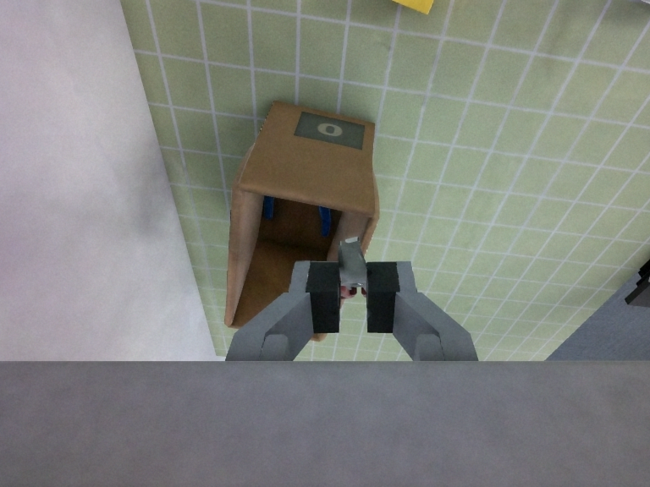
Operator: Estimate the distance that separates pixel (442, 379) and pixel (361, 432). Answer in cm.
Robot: approx 1.9 centimetres
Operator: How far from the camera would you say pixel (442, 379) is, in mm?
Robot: That's 73 millimetres.
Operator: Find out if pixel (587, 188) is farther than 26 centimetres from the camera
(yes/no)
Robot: Yes
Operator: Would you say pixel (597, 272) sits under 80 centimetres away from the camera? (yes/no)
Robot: Yes
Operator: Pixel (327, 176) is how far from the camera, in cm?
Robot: Close to 28.0 centimetres.
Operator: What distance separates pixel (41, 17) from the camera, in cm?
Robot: About 23.8 centimetres from the camera.
